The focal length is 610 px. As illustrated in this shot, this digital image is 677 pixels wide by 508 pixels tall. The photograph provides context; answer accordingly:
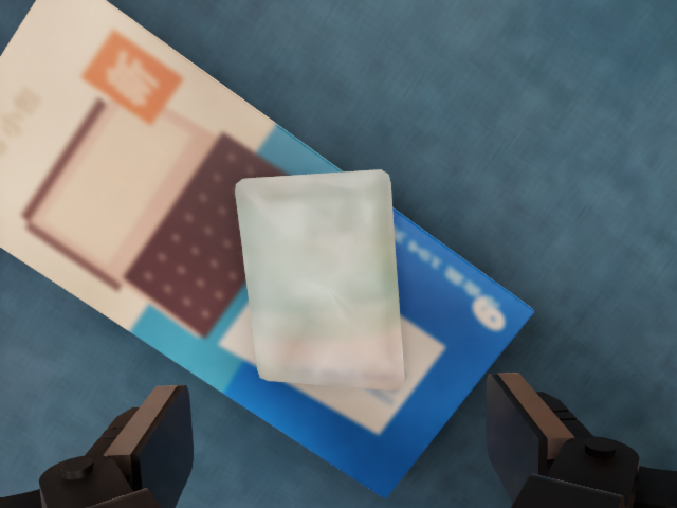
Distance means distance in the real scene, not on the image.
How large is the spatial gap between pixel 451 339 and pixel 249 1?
163mm

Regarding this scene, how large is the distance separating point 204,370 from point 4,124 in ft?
0.373

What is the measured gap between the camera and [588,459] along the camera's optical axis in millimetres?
101

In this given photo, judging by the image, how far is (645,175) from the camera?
10.84 inches

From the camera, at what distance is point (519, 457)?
0.123 meters

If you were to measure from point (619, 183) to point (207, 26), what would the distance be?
193mm

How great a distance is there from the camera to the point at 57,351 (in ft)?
0.917

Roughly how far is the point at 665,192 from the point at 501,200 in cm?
7.5

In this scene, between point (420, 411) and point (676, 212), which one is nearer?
point (420, 411)

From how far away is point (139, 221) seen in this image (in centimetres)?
22.3

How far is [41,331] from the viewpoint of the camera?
278mm

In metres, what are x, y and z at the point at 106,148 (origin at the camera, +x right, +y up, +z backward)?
(-0.083, 0.038, -0.219)

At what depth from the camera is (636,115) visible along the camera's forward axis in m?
0.271

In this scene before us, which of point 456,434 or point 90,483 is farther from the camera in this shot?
point 456,434

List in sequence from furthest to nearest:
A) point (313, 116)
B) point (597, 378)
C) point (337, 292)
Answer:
point (597, 378), point (313, 116), point (337, 292)

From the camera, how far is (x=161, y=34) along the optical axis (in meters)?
0.260

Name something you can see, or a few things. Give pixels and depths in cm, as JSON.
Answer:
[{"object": "pale green small packet", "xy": [326, 283], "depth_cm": 22.3}]

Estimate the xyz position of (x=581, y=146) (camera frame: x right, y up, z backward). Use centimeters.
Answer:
(10.8, 4.8, -27.2)
